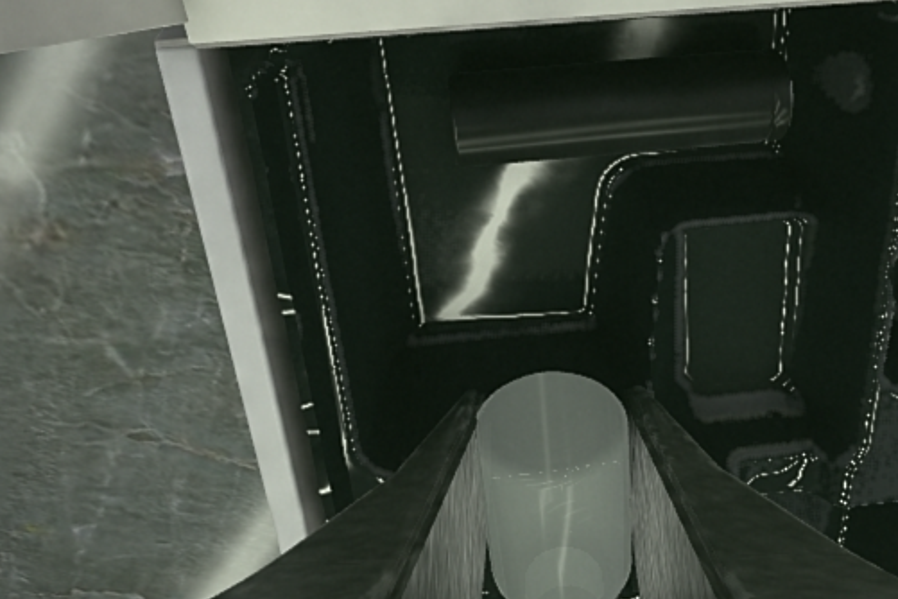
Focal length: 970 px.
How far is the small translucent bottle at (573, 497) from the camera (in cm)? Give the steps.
True size: about 1.9 cm
Opposite edges: (482, 500), (629, 496)
Size in pixels = sqrt((629 - 482)^2 + (500 - 496)^2) = 147 px
Depth = focal length * true size / size in pixels = 970 * 1.9 / 147 = 12.5 cm
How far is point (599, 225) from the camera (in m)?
0.21
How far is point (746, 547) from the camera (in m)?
0.08
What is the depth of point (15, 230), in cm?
21.6
